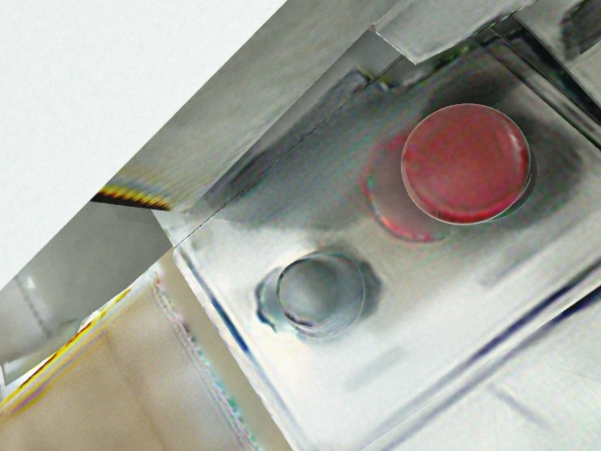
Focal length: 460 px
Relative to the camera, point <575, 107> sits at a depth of 0.148 metres.
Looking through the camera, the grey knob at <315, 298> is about 0.147 metres away.
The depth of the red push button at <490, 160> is 0.129 metres.
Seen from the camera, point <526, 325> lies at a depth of 0.141 metres.
